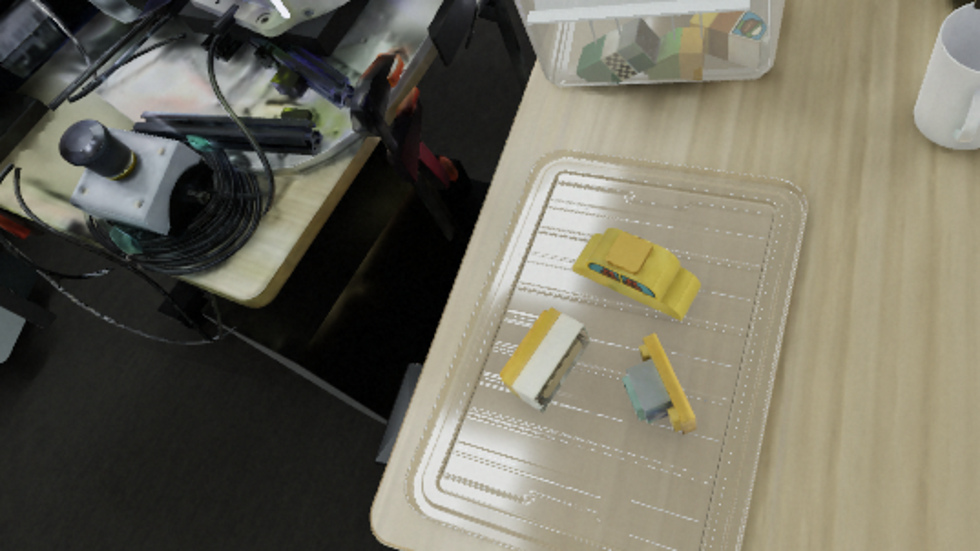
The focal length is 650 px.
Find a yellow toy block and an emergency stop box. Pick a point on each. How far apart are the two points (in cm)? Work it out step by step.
Yellow toy block: at (615, 261), depth ~ 46.6 cm
Emergency stop box: at (130, 185), depth ~ 56.2 cm
Offset in the image plane ~ 41.6 cm
Depth offset = 56.2 - 46.6 = 9.6 cm
Distance = sqrt(offset in the image plane**2 + depth offset**2) = sqrt(41.6**2 + 9.6**2) = 42.7 cm
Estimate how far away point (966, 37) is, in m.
0.490
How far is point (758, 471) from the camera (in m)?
0.426
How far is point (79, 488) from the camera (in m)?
1.437
